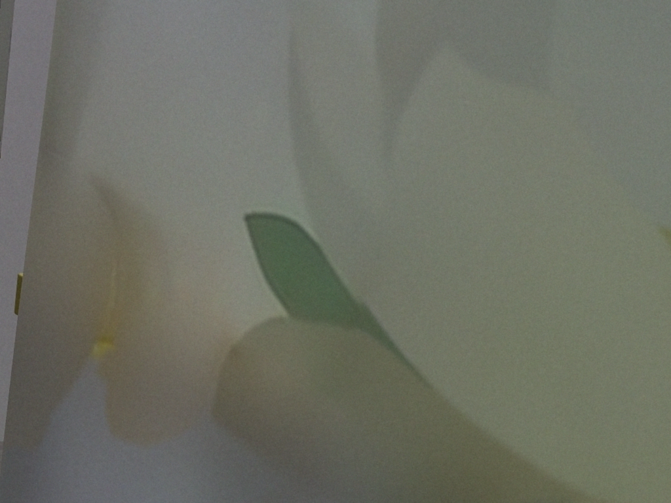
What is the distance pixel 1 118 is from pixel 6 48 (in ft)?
0.129

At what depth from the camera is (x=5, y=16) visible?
1.075 metres

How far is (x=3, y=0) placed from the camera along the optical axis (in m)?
1.071

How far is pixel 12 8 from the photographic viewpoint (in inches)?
42.45

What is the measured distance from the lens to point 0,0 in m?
1.070

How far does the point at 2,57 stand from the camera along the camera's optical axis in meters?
1.080

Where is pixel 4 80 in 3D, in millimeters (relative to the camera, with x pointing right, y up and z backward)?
(-183, 94, -1085)

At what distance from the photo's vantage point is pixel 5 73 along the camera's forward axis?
108.4cm

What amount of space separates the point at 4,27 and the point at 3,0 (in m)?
0.015

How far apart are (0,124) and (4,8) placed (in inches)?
2.57

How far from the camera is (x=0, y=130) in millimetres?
1092

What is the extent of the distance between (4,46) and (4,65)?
0.034ft

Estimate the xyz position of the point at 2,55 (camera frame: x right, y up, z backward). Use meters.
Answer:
(-0.183, 0.108, -1.080)

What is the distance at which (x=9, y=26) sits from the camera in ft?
3.538

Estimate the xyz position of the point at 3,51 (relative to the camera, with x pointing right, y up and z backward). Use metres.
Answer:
(-0.182, 0.110, -1.080)

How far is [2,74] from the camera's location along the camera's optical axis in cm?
108.3

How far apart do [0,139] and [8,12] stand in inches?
2.81
